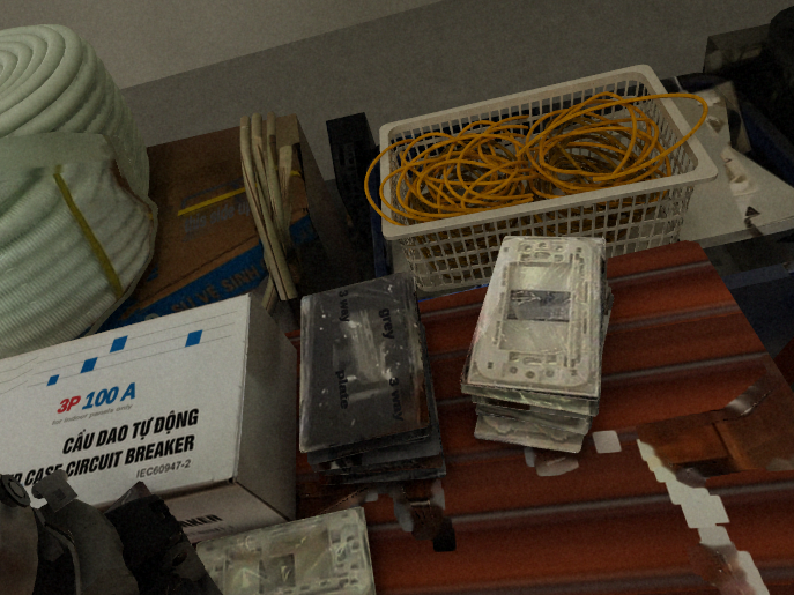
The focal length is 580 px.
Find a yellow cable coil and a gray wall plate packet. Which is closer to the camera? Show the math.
Yellow cable coil: at (503, 194), depth ≈ 77.4 cm
Gray wall plate packet: at (349, 365), depth ≈ 39.9 cm
Compare the depths: 39.9 < 77.4
Answer: gray wall plate packet
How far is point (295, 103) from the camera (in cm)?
191.7
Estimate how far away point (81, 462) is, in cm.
39.6
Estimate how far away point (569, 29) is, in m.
1.724
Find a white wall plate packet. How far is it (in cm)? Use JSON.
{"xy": [525, 325], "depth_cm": 37.8}
